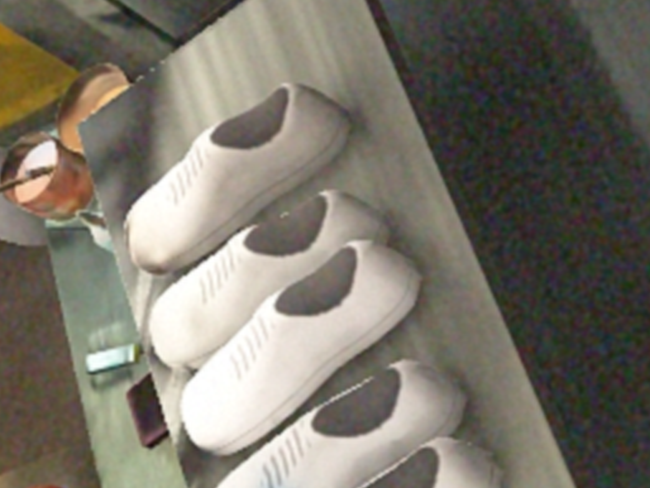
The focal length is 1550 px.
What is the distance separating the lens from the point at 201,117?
172.2 cm

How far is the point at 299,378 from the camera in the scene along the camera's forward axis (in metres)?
1.481

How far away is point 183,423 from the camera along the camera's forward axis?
1.587m

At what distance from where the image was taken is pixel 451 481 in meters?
1.303

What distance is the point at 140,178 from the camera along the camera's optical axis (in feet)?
5.719

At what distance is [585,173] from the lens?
165.2cm

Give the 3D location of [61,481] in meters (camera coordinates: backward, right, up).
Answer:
(-2.239, -0.366, -0.336)

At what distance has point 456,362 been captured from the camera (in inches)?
56.02

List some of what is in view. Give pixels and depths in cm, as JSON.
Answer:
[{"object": "white shoe", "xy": [325, 309], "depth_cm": 144.1}]

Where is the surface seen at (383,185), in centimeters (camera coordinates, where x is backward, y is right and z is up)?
(-154.4, 5.8, 5.8)

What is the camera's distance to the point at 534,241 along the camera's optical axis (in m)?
1.659
